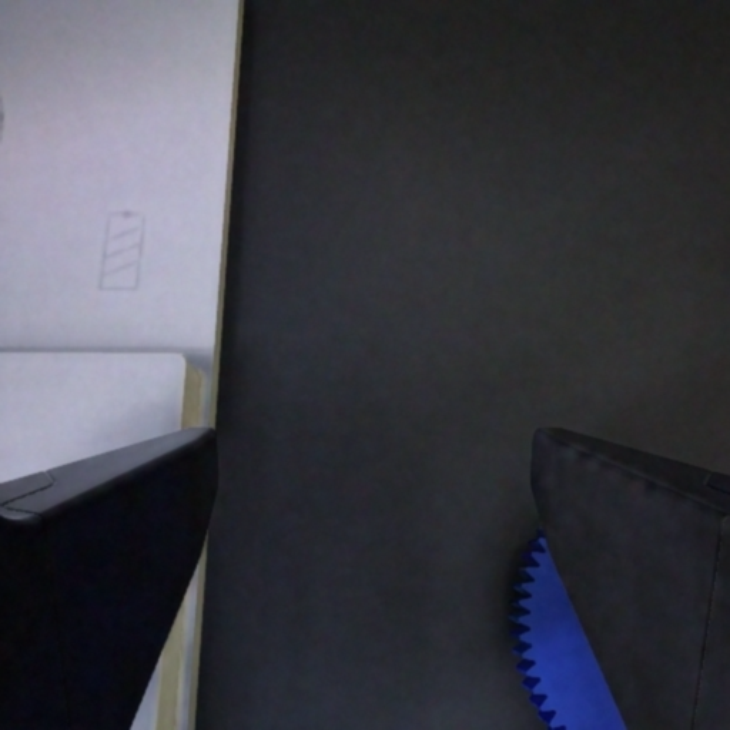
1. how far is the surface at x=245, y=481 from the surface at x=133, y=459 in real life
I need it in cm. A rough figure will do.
about 7 centimetres
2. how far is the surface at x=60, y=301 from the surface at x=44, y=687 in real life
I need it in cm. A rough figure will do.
about 11 centimetres
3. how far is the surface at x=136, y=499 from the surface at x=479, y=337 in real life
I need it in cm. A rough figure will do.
about 10 centimetres
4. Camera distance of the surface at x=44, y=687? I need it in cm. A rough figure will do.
about 6 centimetres
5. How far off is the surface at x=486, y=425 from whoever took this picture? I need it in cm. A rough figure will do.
about 15 centimetres
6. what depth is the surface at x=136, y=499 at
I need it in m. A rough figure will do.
about 0.08 metres
